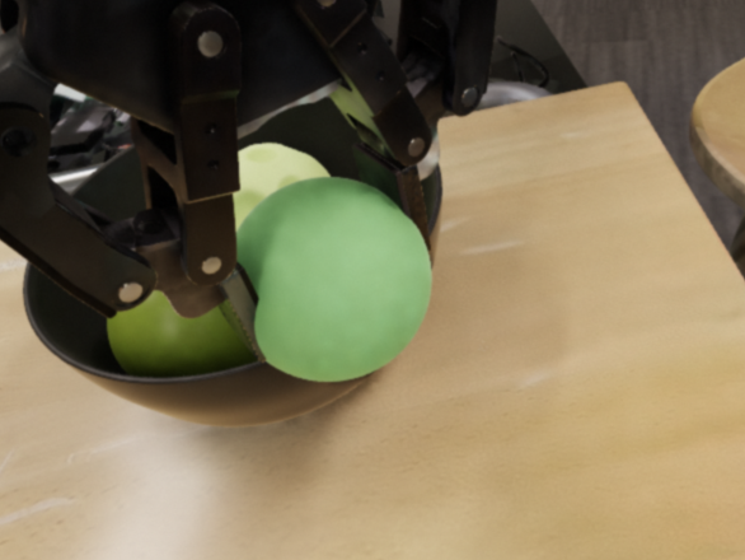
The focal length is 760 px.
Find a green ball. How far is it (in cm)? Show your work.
Location: (356, 269)
Endpoints: (313, 178), (362, 376)
Apparent size = √((362 − 313)² + (376 − 178)²) = 204 px
Physical size ≈ 5.8 cm
Distance from the camera = focal length × physical size ÷ apparent size = 760 × 5.8 ÷ 204 = 21.6 cm
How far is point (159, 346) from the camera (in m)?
0.28
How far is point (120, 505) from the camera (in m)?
0.30
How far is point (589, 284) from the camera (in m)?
0.34
